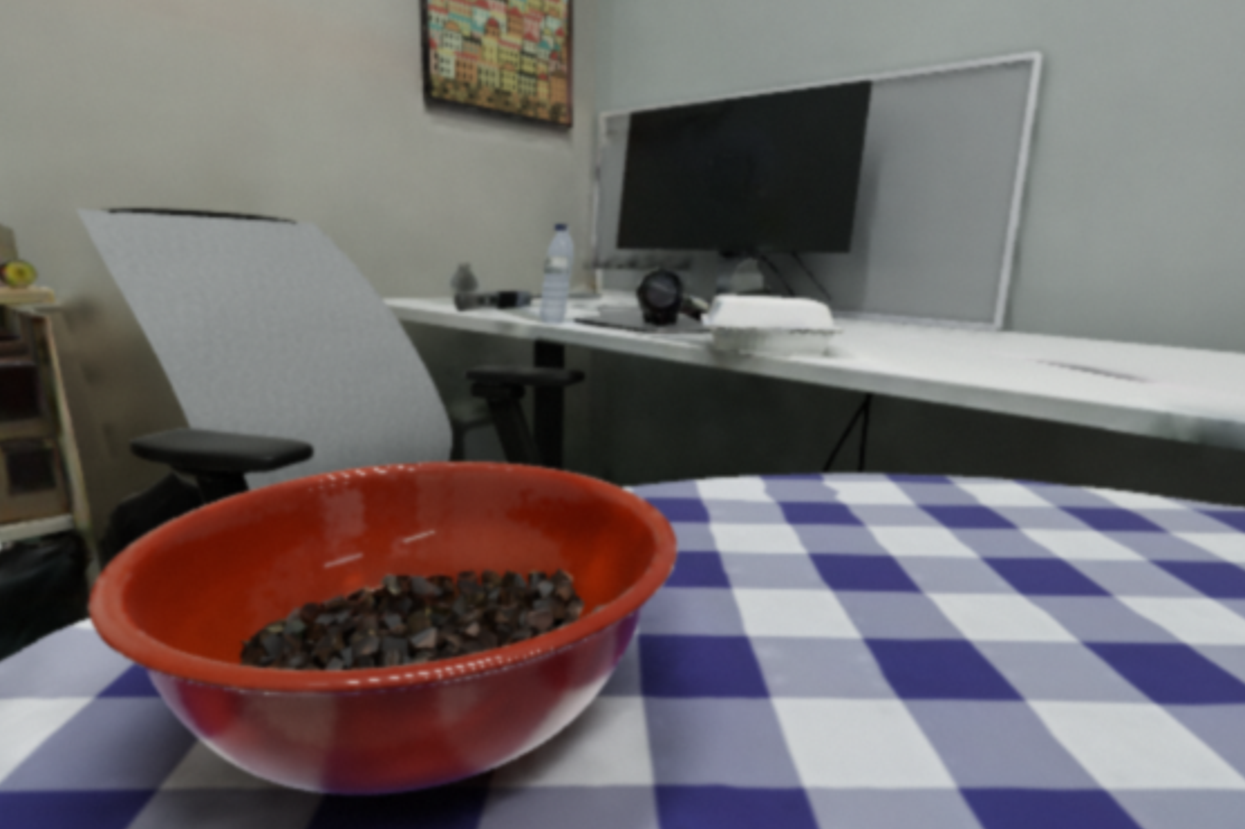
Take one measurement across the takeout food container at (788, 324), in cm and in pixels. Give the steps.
Real size: about 20.0 cm
Endpoints: (703, 321), (839, 327)
Size in pixels = sqrt((839 - 703)^2 + (327 - 321)^2) = 136 px
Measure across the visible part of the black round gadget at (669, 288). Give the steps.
Real size: about 9.9 cm
Endpoints: (665, 269), (676, 323)
Size in pixels = sqrt((676 - 665)^2 + (323 - 269)^2) = 55 px
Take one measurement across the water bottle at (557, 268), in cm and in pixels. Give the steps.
Real size: about 18.2 cm
Endpoints: (552, 324), (562, 224)
Size in pixels = sqrt((562 - 552)^2 + (324 - 224)^2) = 100 px
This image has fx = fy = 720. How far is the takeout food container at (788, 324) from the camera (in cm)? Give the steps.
Depth = focal length * real size / size in pixels = 720 * 20.0 / 136 = 105.9 cm
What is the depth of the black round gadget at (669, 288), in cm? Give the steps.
Depth = focal length * real size / size in pixels = 720 * 9.9 / 55 = 129.6 cm
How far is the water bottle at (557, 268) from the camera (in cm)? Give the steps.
Depth = focal length * real size / size in pixels = 720 * 18.2 / 100 = 131.0 cm
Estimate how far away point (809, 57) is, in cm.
174.7
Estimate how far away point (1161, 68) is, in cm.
131.1
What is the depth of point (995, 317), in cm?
149.2
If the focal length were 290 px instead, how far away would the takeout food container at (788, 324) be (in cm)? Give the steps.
Depth = focal length * real size / size in pixels = 290 * 20.0 / 136 = 42.6 cm
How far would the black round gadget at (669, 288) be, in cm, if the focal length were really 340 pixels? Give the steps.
Depth = focal length * real size / size in pixels = 340 * 9.9 / 55 = 61.2 cm
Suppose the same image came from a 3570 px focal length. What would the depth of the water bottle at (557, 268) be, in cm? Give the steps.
Depth = focal length * real size / size in pixels = 3570 * 18.2 / 100 = 649.7 cm
